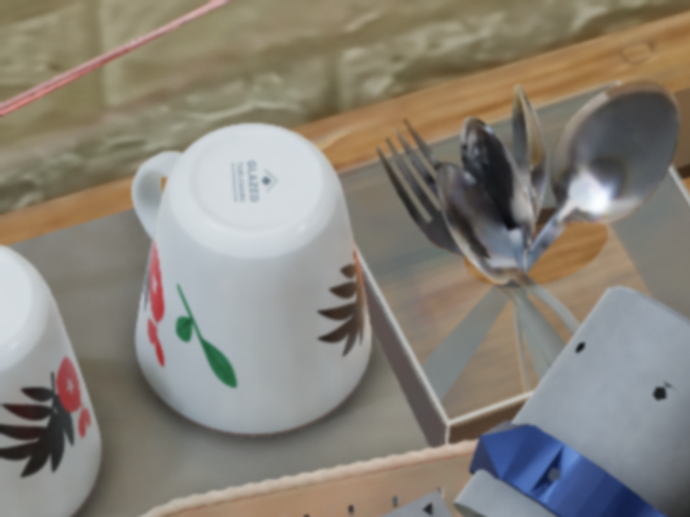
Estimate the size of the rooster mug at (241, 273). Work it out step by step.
Real size ~ 11.1 cm
Opposite edges: (218, 129), (269, 436)
Size in the image = sqrt((269 - 218)**2 + (436 - 129)**2) = 311 px
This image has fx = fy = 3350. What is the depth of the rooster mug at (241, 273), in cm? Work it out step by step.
Distance from the camera = focal length * real size / size in the image = 3350 * 11.1 / 311 = 119.6 cm
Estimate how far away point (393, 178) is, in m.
1.188
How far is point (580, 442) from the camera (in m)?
0.827
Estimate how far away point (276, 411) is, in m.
1.152
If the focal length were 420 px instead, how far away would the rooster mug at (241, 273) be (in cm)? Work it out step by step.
Distance from the camera = focal length * real size / size in the image = 420 * 11.1 / 311 = 15.0 cm
